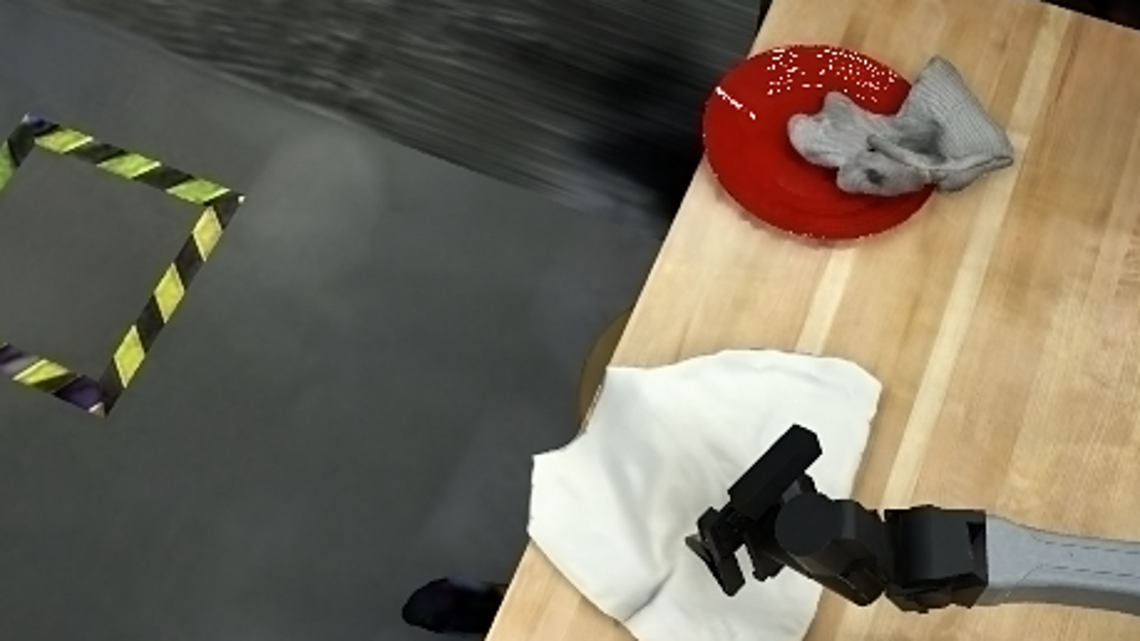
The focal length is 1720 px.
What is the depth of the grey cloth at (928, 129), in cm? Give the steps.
True size ≈ 19.8 cm
Endpoints: (824, 166), (985, 110)
Size in pixels = √((985 − 824)² + (166 − 110)²) = 170 px
Distance = focal length × true size ÷ size in pixels = 1720 × 19.8 ÷ 170 = 200.3 cm
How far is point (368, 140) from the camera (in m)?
3.214
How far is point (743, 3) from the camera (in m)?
3.376
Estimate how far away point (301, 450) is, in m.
2.864
